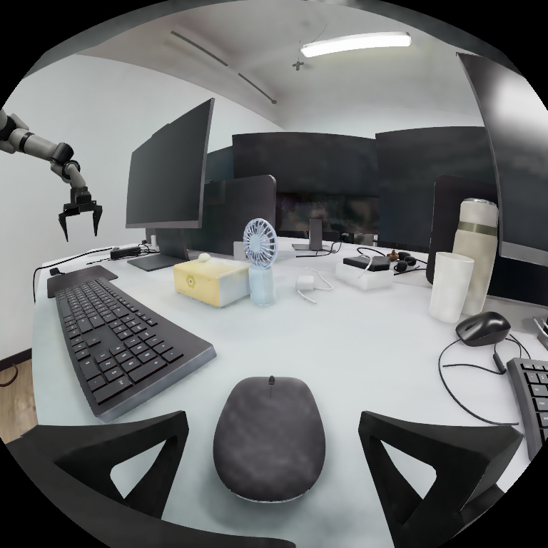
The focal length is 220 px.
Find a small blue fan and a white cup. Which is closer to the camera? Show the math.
Small blue fan: pixel (256, 276), depth ≈ 33.1 cm
White cup: pixel (449, 289), depth ≈ 24.6 cm
Depths: 24.6 < 33.1
Closer: white cup
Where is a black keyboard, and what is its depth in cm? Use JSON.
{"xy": [115, 347], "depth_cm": 18.1}
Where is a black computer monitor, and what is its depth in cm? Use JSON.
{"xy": [153, 180], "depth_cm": 57.0}
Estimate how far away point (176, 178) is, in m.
0.492
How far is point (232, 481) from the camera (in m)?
0.072
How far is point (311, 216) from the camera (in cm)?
80.6
